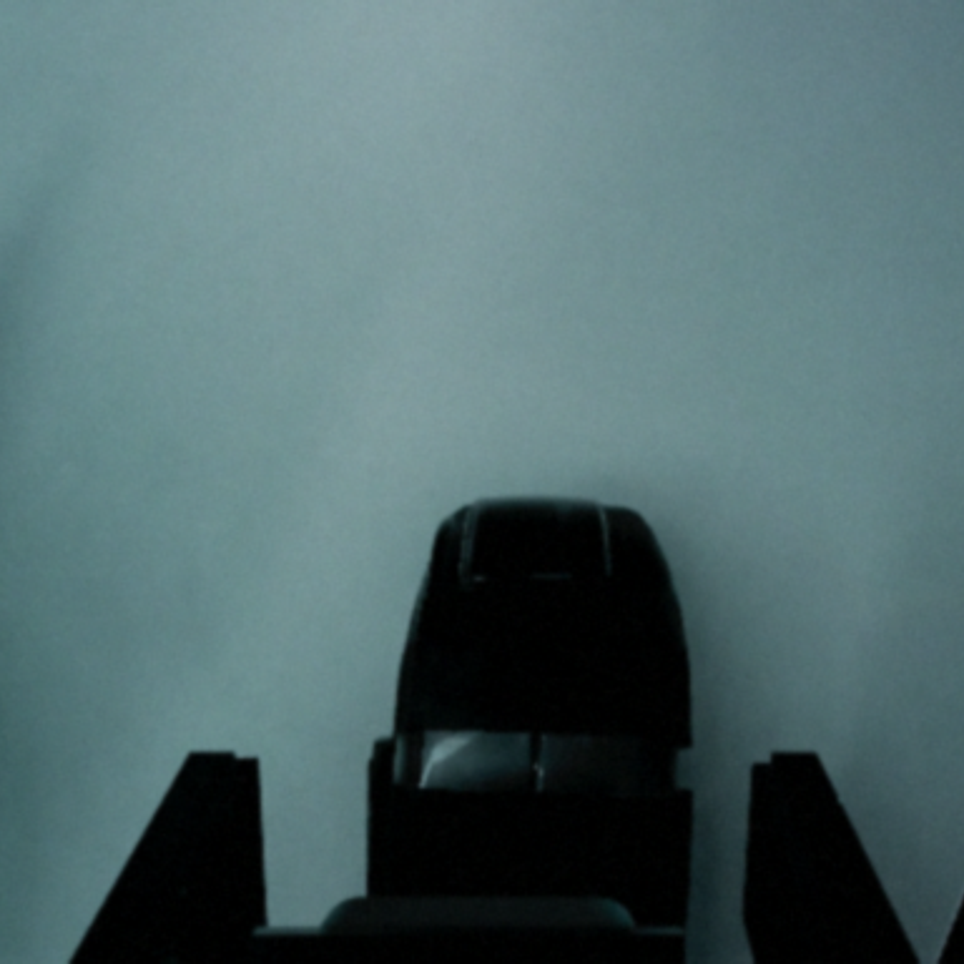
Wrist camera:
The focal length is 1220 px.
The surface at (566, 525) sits 0.048 m from the gripper's fingertips.
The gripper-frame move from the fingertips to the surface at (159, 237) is 0.075 m left, 0.076 m up and 0.109 m forward.
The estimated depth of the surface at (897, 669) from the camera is 0.250 m.
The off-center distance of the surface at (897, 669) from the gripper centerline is 0.079 m right.
